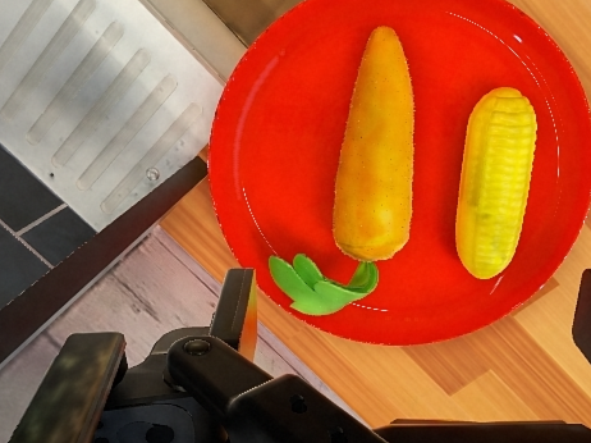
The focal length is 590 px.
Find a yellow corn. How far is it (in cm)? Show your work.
Location: (505, 163)
Opposite edges: (482, 279), (507, 87)
Size in pixels = √((507 - 482)² + (279 - 87)²) = 194 px
Real size ≈ 9.0 cm
Depth = focal length · real size / size in pixels = 590 · 9.0 / 194 = 27.4 cm
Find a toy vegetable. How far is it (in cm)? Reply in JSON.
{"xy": [365, 159], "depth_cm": 26.5}
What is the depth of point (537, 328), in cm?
32.4
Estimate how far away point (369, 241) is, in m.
0.274
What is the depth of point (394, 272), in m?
0.321
